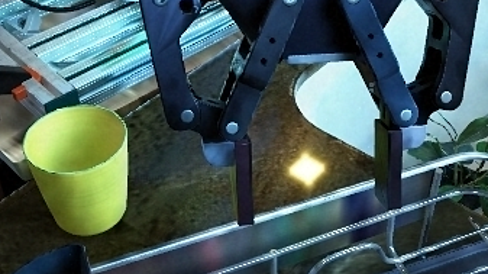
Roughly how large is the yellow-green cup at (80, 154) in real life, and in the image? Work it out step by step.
Actual size ≈ 10.2 cm
Edges: (61, 109), (112, 227)
Apparent size = √((112 − 61)² + (227 − 109)²) = 129 px
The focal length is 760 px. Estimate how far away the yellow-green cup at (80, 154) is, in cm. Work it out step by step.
Distance from the camera = focal length × actual size ÷ apparent size = 760 × 10.2 ÷ 129 = 60.1 cm
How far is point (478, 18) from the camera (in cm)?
114.9
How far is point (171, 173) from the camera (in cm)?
66.7
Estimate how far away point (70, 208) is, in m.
0.57
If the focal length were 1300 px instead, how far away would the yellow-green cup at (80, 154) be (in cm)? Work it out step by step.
Distance from the camera = focal length × actual size ÷ apparent size = 1300 × 10.2 ÷ 129 = 102.8 cm
